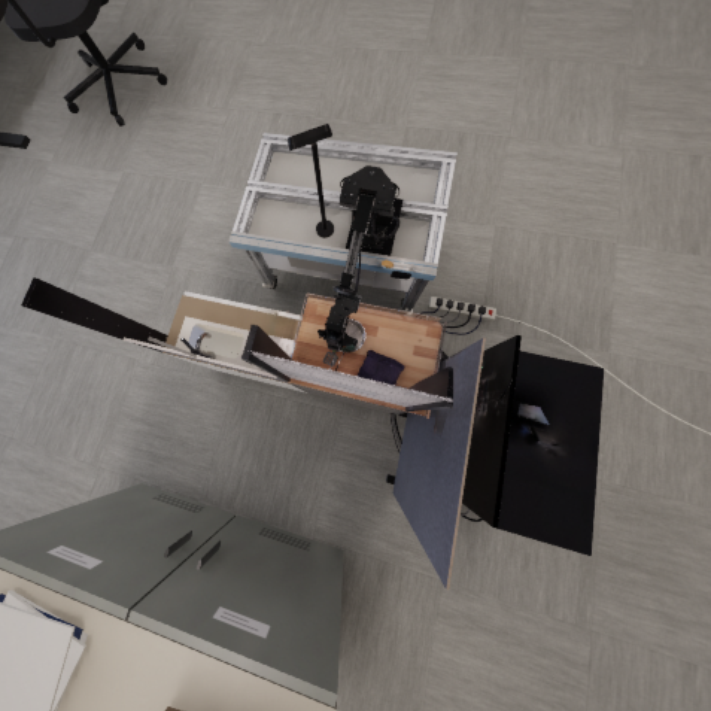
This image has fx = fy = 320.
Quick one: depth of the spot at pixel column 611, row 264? about 1.57 m
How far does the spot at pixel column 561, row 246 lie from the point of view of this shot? about 1.58 m
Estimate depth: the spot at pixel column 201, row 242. about 1.53 m
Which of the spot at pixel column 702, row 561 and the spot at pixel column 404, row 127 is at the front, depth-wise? the spot at pixel column 702, row 561
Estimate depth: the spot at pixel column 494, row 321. about 1.51 m
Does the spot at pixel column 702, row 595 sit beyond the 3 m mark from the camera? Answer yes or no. no
